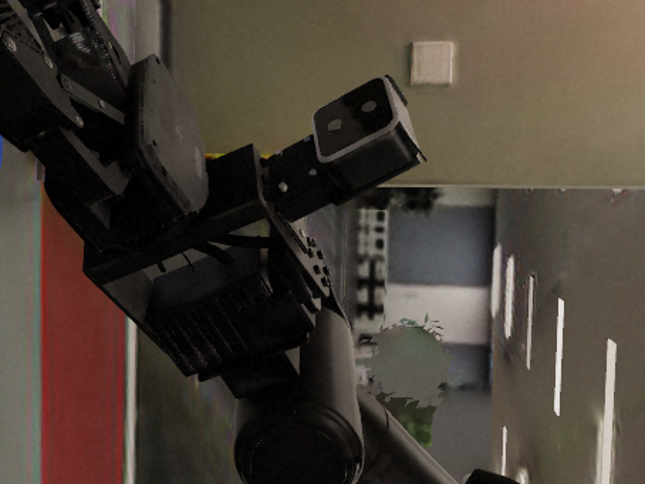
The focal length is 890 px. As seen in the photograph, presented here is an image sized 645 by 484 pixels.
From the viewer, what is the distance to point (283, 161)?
437mm

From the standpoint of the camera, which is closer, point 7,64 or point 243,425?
point 7,64

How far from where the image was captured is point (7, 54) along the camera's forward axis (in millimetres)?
311

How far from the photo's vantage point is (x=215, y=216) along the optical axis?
0.42 metres

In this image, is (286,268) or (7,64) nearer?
(7,64)

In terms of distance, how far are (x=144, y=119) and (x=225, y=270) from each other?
0.12 metres

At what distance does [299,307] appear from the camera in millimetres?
467

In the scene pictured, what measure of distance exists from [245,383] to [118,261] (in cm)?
11.0

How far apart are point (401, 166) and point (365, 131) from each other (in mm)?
25

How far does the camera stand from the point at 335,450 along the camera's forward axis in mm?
485

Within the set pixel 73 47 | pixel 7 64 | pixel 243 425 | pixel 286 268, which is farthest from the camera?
pixel 243 425

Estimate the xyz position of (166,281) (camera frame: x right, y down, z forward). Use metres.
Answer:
(-0.086, 0.022, 0.491)

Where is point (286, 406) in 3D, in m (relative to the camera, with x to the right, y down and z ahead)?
(-0.020, 0.089, 0.481)

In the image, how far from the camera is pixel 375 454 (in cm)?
52.0

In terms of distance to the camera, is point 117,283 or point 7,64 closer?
point 7,64

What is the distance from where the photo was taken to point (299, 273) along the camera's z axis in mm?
461

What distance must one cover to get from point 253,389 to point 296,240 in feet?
0.35

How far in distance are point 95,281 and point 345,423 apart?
15.4 centimetres

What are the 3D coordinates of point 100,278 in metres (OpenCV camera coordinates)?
(-0.109, 0.018, 0.439)

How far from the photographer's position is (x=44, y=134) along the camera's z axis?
339 mm

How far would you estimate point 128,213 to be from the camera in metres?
0.40

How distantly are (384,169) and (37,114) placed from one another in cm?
15.6

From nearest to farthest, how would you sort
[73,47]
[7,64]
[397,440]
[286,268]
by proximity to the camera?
[7,64] → [73,47] → [286,268] → [397,440]
